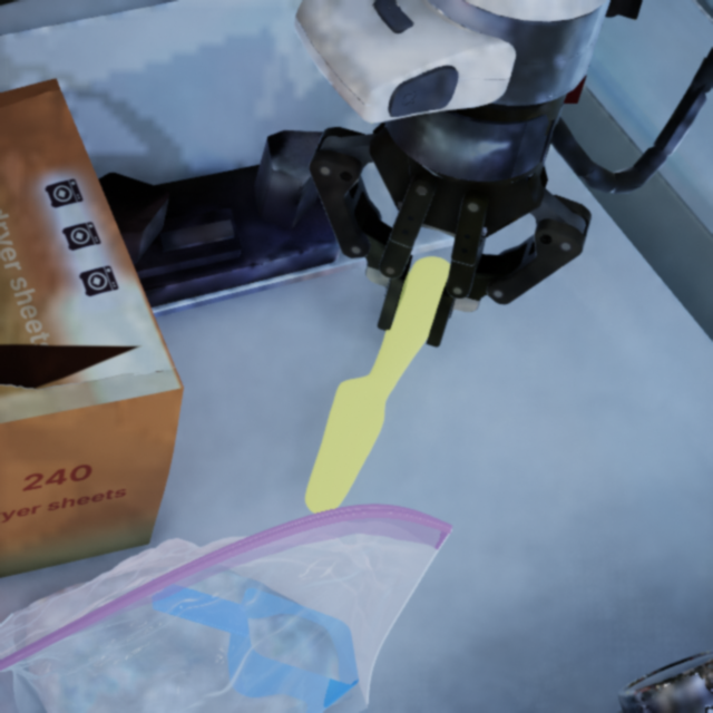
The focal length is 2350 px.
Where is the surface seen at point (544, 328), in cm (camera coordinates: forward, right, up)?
(119.7, 9.5, 1.4)

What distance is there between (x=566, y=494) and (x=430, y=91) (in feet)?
0.808

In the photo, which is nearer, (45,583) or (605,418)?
(45,583)

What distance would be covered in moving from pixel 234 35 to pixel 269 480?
0.290 meters

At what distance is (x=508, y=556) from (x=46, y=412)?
26.1cm

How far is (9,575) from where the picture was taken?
3.416ft

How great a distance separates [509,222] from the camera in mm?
1084

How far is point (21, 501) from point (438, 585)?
0.675 ft

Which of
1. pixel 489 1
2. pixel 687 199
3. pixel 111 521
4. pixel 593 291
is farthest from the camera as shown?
pixel 687 199

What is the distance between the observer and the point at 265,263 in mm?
1161

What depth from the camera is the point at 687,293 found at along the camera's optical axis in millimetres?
1328

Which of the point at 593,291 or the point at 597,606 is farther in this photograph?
the point at 593,291

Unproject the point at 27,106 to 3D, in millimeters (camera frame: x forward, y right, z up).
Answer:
(1036, -145, 110)

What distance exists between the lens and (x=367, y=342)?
1.168 meters

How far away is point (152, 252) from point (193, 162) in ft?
0.290

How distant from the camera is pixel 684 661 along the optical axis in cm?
95.8

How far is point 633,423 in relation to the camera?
3.835 ft

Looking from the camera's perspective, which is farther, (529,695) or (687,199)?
(687,199)

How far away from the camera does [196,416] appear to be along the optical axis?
111.8 centimetres

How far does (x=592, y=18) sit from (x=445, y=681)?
0.987ft

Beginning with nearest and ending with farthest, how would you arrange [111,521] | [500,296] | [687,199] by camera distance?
[111,521], [500,296], [687,199]

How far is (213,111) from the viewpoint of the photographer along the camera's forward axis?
1237 mm

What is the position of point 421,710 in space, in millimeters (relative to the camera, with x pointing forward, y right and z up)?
(1041, 29, -156)
